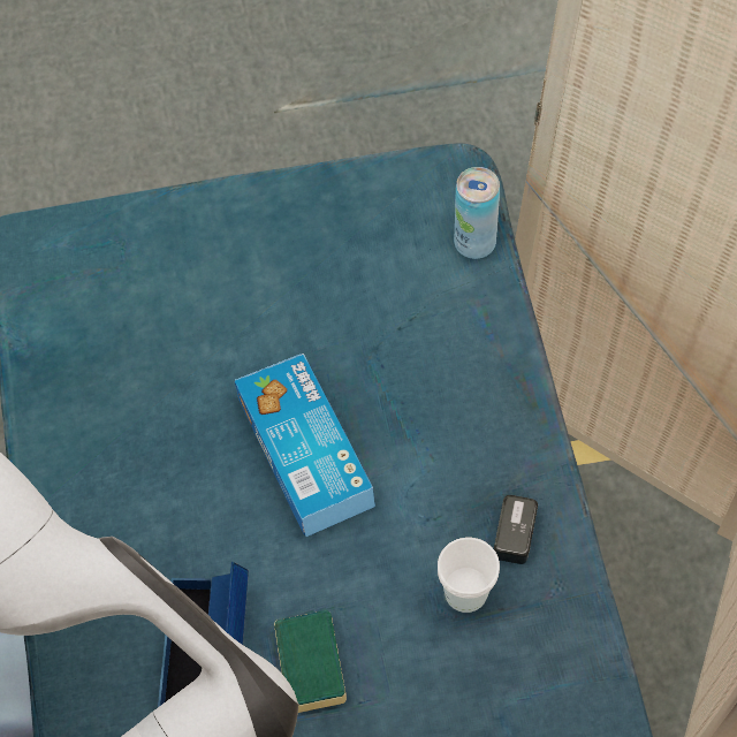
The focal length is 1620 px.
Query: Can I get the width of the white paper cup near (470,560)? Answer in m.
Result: The white paper cup near (470,560): about 0.07 meters.
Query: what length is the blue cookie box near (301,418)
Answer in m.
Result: 0.22 meters or so.
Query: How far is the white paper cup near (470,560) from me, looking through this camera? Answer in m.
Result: Estimated at 1.97 meters.
